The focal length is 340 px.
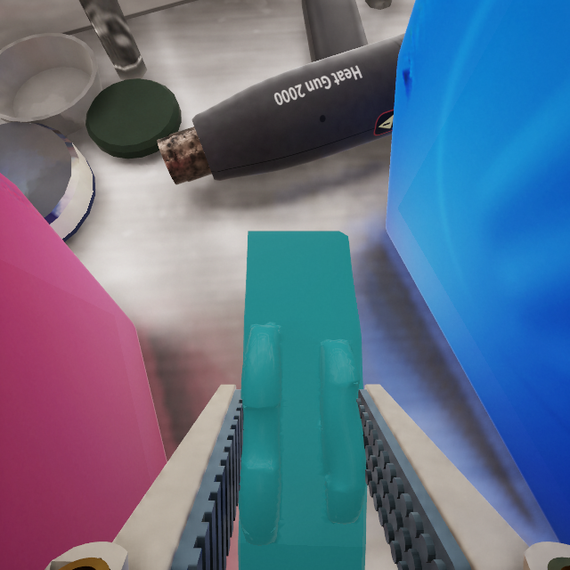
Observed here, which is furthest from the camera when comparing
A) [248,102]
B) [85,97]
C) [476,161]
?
[85,97]

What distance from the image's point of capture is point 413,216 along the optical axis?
22.4cm

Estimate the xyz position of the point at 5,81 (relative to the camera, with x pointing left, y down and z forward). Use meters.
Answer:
(0.258, -0.188, 0.319)

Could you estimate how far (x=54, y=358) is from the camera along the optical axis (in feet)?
0.473

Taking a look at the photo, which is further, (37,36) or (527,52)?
(37,36)

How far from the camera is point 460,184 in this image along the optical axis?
17.2 cm

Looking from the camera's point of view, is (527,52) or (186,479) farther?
(527,52)

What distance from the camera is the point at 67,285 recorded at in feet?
0.573

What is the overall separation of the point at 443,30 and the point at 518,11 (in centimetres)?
3.8

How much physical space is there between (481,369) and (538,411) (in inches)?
1.54

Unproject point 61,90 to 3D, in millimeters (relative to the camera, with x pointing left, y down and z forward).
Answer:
(212, -185, 328)

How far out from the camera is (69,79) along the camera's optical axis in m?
0.332

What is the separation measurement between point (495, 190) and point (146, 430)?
22.4cm

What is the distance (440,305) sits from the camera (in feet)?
0.764

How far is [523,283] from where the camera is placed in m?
0.157

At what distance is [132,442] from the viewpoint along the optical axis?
184 millimetres

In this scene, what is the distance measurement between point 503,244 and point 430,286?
7.9 centimetres

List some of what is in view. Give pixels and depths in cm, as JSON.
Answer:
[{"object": "teal flat strip", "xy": [311, 356], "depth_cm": 9.8}, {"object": "hot air gun", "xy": [296, 111], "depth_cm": 24.5}]
